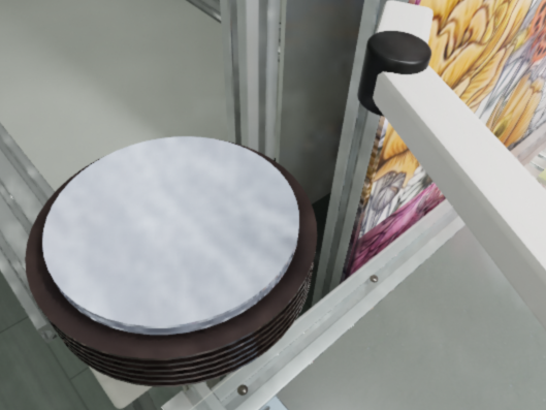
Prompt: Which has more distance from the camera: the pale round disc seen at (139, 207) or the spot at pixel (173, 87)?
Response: The spot at pixel (173, 87).

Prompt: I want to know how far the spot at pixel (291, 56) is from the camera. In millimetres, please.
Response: About 457 millimeters.

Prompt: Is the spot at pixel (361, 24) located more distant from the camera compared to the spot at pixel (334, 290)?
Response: Nope.

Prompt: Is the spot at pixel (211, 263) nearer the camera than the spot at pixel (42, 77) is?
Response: Yep.

